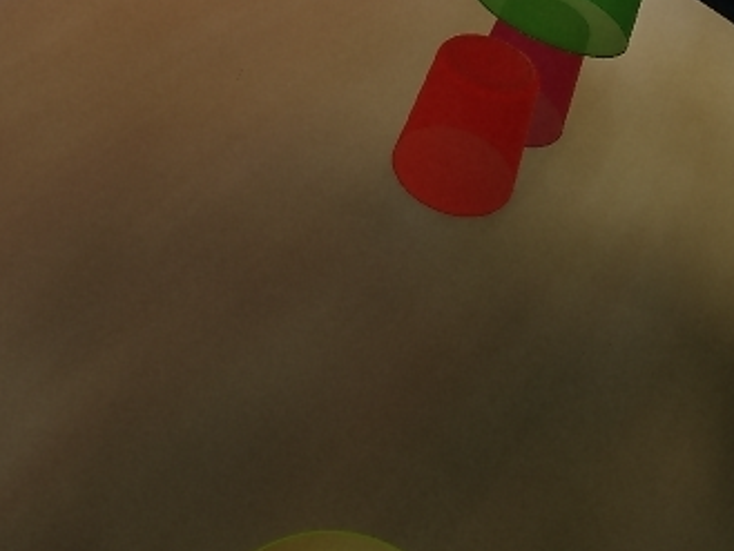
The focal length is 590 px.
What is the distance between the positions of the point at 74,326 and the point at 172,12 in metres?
0.279

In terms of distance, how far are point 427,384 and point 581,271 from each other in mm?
122

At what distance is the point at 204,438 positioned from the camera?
0.808 ft

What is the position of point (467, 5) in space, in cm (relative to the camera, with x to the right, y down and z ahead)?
(8.8, -23.3, 46.9)

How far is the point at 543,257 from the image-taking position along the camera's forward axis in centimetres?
32.7

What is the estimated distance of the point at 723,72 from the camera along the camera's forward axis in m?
0.498

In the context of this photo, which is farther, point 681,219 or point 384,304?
point 681,219

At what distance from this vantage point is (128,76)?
14.58 inches

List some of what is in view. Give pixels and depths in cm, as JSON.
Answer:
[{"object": "red plastic cup", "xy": [476, 126], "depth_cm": 28.6}]

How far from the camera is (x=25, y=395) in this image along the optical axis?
0.243 metres

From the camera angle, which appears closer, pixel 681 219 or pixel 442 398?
pixel 442 398

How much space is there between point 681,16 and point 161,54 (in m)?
0.530

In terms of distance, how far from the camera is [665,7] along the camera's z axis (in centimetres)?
55.1

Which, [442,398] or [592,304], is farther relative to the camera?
[592,304]

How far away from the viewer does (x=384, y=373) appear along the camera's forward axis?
275 millimetres

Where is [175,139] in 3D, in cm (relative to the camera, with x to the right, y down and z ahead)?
(-11.5, -8.5, 34.1)

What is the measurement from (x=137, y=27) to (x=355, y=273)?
0.897 ft

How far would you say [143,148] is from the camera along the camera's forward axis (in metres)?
0.335
